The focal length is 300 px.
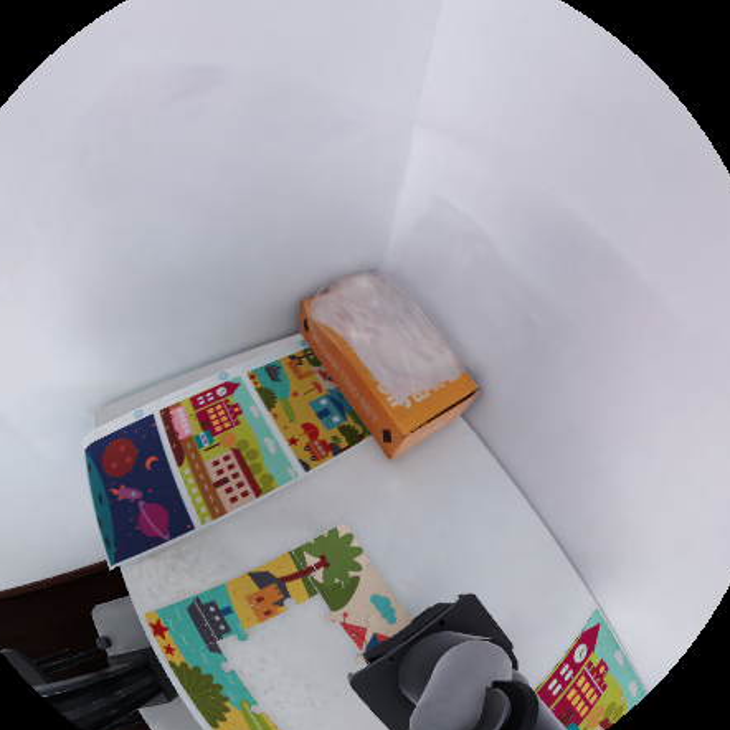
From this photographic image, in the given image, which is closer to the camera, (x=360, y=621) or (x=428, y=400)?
(x=360, y=621)

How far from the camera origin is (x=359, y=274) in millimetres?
404

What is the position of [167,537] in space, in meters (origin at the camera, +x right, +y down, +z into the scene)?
(-0.193, 0.170, 0.218)

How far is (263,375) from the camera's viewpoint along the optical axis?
0.369m

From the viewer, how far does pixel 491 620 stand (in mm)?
141

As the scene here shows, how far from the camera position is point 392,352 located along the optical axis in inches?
13.33

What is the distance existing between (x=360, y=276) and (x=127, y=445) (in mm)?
366

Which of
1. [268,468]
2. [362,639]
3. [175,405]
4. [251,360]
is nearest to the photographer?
[362,639]

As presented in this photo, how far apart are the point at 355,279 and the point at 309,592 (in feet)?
1.202

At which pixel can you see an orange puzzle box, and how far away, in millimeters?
(393, 423), 291 millimeters

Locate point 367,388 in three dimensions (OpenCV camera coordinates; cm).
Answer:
(0.3, 2.5, 31.3)

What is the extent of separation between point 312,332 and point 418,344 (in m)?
0.137

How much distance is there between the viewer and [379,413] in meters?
0.310

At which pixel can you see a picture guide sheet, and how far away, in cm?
(303,426), 33.4 cm

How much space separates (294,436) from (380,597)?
196mm

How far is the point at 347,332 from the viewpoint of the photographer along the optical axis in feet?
1.149

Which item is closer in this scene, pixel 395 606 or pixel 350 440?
pixel 395 606

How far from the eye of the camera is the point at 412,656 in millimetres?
115

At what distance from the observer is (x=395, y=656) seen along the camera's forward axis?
12.1 cm
